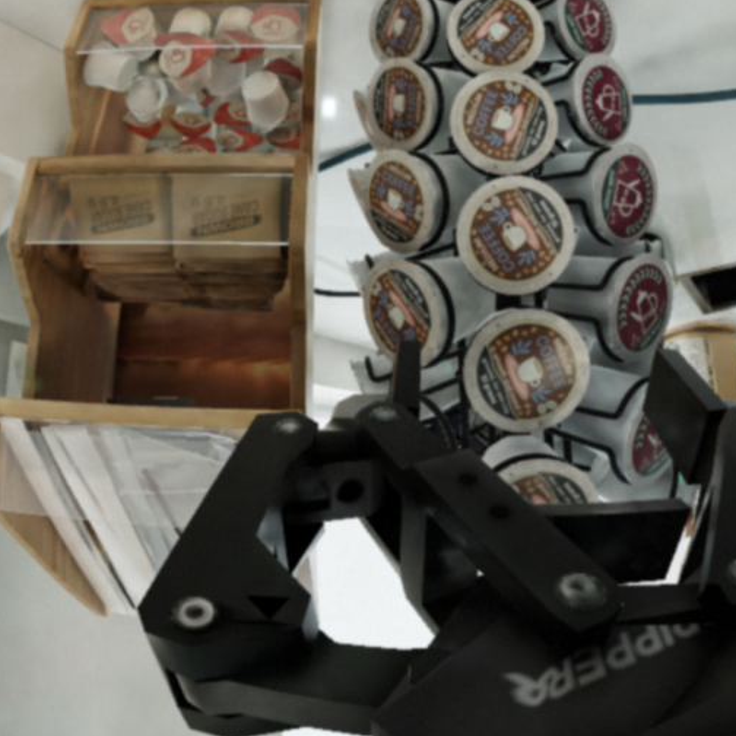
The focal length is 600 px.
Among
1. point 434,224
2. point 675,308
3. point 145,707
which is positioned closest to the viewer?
point 434,224

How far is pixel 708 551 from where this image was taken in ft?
0.254

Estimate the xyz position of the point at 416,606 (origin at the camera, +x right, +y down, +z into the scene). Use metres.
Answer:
(0.008, 0.046, 0.108)

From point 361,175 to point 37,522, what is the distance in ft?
0.897

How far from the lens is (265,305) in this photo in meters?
0.396

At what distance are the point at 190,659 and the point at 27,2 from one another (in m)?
0.438

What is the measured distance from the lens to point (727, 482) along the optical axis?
8.7 centimetres

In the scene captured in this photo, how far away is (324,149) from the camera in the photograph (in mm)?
530

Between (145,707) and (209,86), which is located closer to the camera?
(209,86)

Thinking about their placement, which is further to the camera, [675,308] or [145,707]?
[675,308]

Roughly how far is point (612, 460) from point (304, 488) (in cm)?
16.3

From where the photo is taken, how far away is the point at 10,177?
368mm

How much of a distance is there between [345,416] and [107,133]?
373 mm

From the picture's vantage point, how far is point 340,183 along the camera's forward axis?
0.594m

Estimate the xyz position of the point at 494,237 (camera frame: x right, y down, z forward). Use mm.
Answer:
(52, -54, 239)

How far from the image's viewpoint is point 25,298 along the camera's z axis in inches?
12.05

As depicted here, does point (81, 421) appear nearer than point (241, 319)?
Yes

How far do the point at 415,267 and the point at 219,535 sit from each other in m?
0.176

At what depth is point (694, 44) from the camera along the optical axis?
1.159 feet

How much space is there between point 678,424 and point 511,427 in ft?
0.321

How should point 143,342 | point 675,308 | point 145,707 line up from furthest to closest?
1. point 675,308
2. point 145,707
3. point 143,342

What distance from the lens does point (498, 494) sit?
89 mm

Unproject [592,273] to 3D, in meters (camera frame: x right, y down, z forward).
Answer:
(0.100, -0.041, 0.252)
